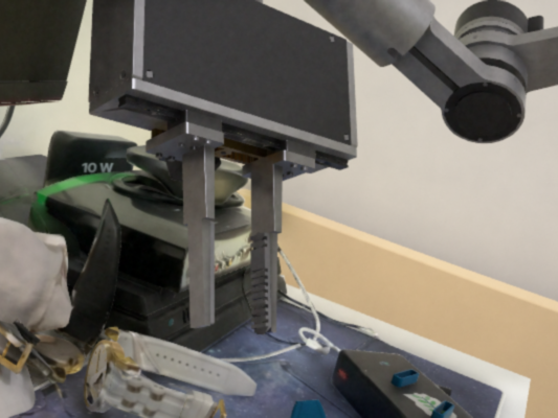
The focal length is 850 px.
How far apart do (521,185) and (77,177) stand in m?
0.801

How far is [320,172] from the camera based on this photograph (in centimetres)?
144.4

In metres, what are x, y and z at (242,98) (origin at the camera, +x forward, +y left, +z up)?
(0.461, 0.020, 0.060)

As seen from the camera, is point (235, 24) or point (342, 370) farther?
point (342, 370)

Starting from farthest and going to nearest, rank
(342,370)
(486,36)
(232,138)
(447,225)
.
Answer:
(447,225)
(342,370)
(486,36)
(232,138)

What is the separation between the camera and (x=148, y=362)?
2.114ft

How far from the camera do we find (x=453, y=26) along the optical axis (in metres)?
1.343

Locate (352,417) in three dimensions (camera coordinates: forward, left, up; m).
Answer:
(0.690, -0.059, -0.170)

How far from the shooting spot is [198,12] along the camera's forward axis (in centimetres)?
45.3

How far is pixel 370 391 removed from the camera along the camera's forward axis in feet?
2.245

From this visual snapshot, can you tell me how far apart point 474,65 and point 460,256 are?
2.592 ft

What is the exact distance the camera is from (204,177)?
446 millimetres

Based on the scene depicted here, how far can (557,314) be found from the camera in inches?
50.67

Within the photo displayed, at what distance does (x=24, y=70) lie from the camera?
0.676 metres

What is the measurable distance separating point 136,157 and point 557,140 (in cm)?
79.5

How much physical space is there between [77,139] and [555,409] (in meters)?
0.879

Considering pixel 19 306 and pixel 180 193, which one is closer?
pixel 19 306

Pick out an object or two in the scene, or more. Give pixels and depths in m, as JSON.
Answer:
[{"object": "white strap watch", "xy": [107, 362], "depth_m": 0.565}]
